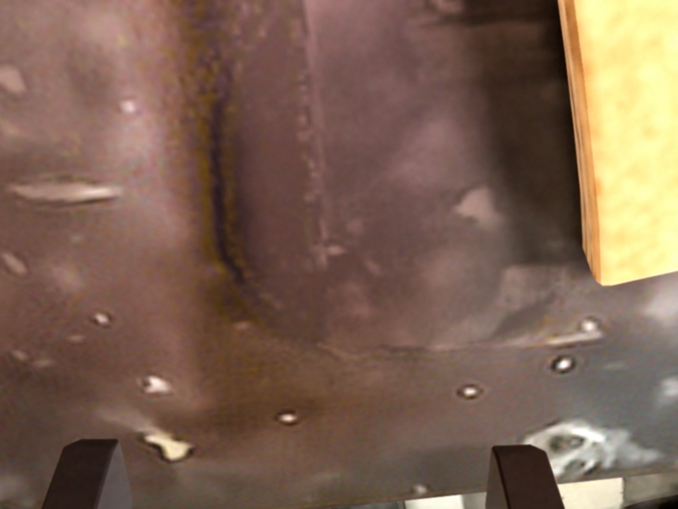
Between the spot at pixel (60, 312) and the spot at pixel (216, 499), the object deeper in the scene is the spot at pixel (216, 499).
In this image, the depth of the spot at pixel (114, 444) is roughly five inches.
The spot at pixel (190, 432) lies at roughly ten inches from the camera.
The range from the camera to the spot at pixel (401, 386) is nine inches.
